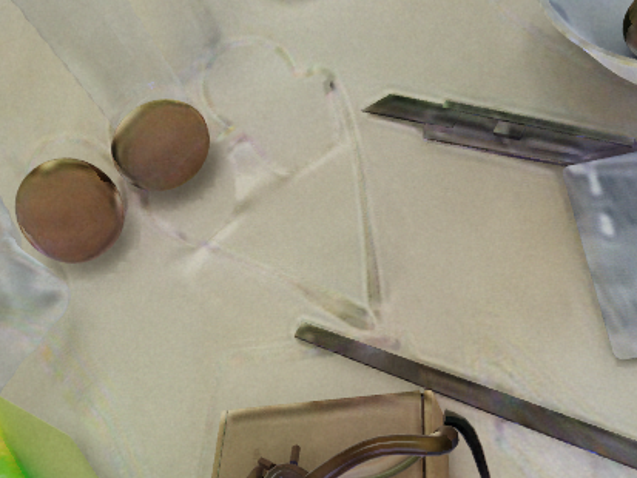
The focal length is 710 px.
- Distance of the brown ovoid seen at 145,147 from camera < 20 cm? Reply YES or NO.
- NO
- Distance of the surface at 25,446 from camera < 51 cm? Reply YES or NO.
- YES
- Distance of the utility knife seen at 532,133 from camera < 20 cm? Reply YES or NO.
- NO
